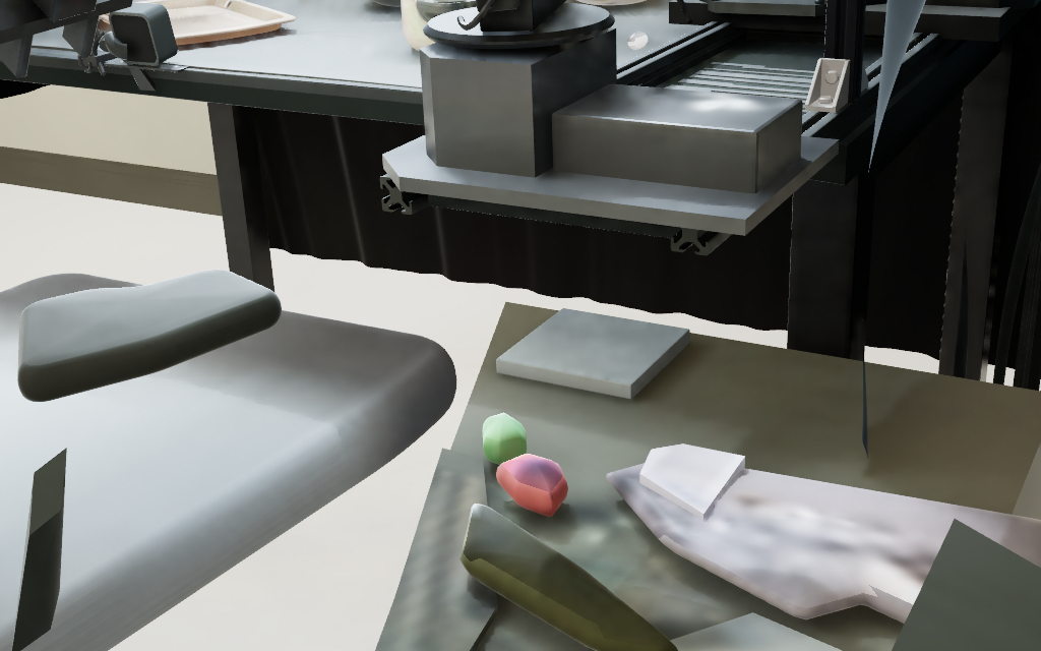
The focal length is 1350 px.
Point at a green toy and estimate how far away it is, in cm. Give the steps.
Pixel: (502, 433)
Endpoints: (483, 438), (526, 438)
Apparent size = 526 - 483 = 43 px
Real size: about 2.8 cm
Distance from the camera = focal length * real size / apparent size = 1350 * 2.8 / 43 = 87.9 cm
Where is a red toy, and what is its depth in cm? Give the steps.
Pixel: (519, 479)
Endpoints: (516, 503), (548, 459)
Apparent size = sqrt((548 - 516)^2 + (503 - 459)^2) = 54 px
Real size: about 3.3 cm
Distance from the camera = focal length * real size / apparent size = 1350 * 3.3 / 54 = 82.5 cm
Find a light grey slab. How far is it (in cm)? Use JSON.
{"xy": [599, 338], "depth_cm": 102.9}
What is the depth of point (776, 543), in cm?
73.3
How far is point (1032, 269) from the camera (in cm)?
129.4
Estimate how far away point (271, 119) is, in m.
2.12
